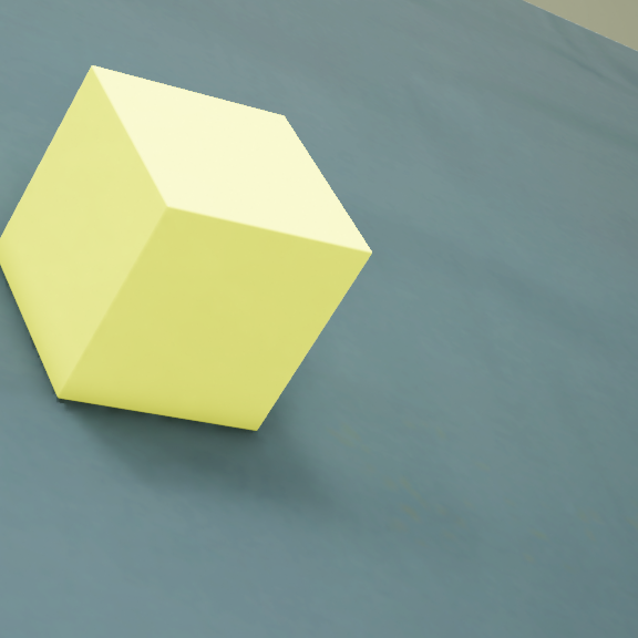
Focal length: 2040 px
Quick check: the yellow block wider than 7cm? No.
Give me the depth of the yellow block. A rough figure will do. The yellow block has a depth from the camera of 32cm.
